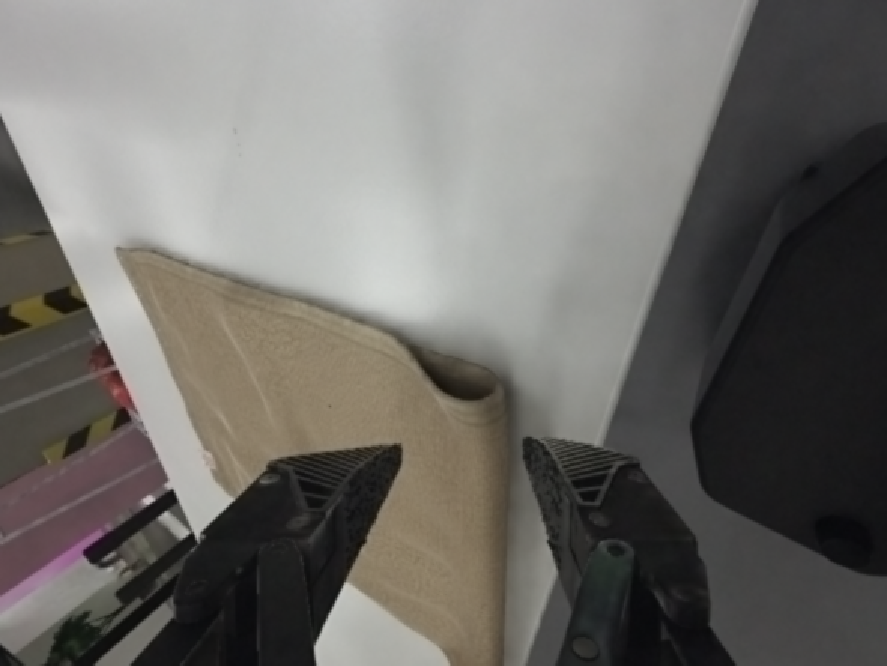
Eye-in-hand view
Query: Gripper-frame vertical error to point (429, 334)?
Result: Up: 3.4 centimetres
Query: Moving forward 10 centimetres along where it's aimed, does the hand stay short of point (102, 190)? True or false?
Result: True
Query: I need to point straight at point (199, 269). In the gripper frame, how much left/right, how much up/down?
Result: Left: 20.2 centimetres / up: 6.8 centimetres
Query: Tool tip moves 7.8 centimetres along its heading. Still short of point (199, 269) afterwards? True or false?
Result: True
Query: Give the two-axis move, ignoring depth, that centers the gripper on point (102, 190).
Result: Left: 30.9 centimetres / up: 13.4 centimetres
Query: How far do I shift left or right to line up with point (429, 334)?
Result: Left: 2.0 centimetres
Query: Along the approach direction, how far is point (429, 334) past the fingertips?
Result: Approx. 5.9 centimetres
